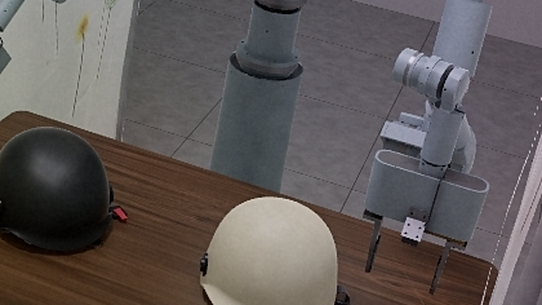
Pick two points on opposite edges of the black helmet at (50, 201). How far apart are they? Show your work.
True size ≈ 22.3 cm
Opposite edges: (18, 134), (74, 249)
Apparent size = √((74 - 18)² + (249 - 134)²) = 128 px
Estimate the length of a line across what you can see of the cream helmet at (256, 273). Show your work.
True size ≈ 21.8 cm
Opposite edges: (209, 297), (332, 237)
Apparent size = √((332 - 209)² + (297 - 237)²) = 137 px
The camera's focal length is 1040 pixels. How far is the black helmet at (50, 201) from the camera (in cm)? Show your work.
Distance = focal length · true size / apparent size = 1040 · 22.3 / 128 = 181.2 cm
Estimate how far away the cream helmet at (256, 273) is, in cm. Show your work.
Distance = focal length · true size / apparent size = 1040 · 21.8 / 137 = 165.5 cm
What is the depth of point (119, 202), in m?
1.91
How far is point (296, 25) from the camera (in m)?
2.17
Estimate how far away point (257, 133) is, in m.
2.22
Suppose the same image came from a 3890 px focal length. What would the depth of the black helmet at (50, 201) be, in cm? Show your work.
Distance = focal length · true size / apparent size = 3890 · 22.3 / 128 = 677.7 cm
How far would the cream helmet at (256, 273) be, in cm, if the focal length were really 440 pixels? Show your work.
Distance = focal length · true size / apparent size = 440 · 21.8 / 137 = 70.0 cm
